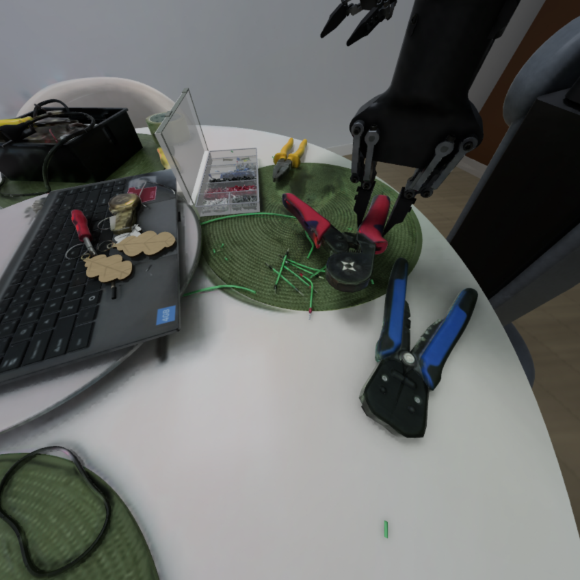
Say whether the green placemat seen at (272, 239) is located less than 500 mm from the camera that shot this. Reply YES or NO. Answer: YES
Give me the depth of the clear compartment box seen at (187, 153). Answer: 351 mm
I want to know how far the spot at (413, 66) is from the camera. Answer: 121 mm
which of the spot at (336, 194) and the spot at (422, 100) does the camera see from farther away Answer: the spot at (336, 194)
Give me the range from the camera to the yellow pliers seen at (282, 170). Answer: 402 mm
Next: the blue wire stripper seen at (401, 379) or the spot at (260, 296), which is closer to the camera? Answer: the blue wire stripper seen at (401, 379)
Estimate depth: the spot at (399, 109). Answer: 146 mm
